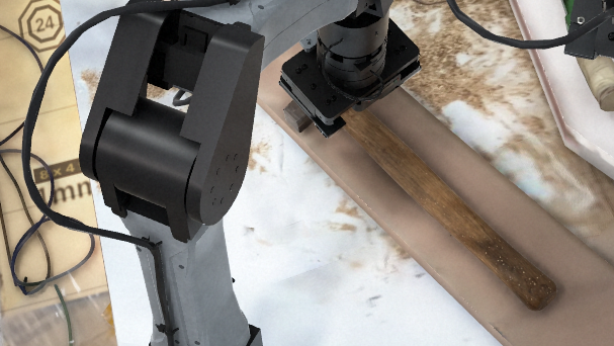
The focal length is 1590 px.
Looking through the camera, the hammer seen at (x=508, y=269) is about 133 cm away.
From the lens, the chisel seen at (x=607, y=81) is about 137 cm away.
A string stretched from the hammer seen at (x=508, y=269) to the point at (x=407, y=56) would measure 20 cm.
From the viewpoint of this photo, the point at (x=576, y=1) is 106 cm away.
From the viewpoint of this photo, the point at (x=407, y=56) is 133 cm away.
